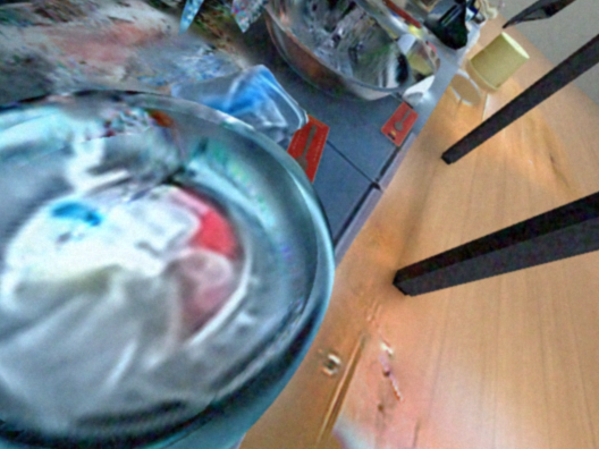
Tell me the distance from the viewpoint to the red cutlery packet at (404, 118).
A: 78.5 cm
B: 26.0 cm
C: 14.9 cm
D: 45.2 cm
D: 45.2 cm
what depth is the pale yellow cylinder at (505, 52) at
A: 244.7 cm
B: 432.4 cm
C: 138.5 cm
C: 138.5 cm
The surface at (142, 259) is how far from the camera?
A: 12.0 cm
B: 19.4 cm
C: 4.6 cm
D: 7.5 cm
B: 19.4 cm
What's the distance from my viewpoint to the surface at (214, 159)?
A: 109.2 cm
B: 10.6 cm
C: 23.0 cm
D: 50.1 cm
C: 23.0 cm
For the round metal container at (343, 62) and the black bag at (452, 13), whose distance to the camera is larger?
A: the round metal container
B: the black bag
B: the black bag
What is the distance between the camera and the surface at (332, 301)?
A: 67.7 cm
B: 44.2 cm
B: 44.2 cm
Is the surface at (45, 188) less than 11 cm out from the lens?
A: Yes
B: No
B: No
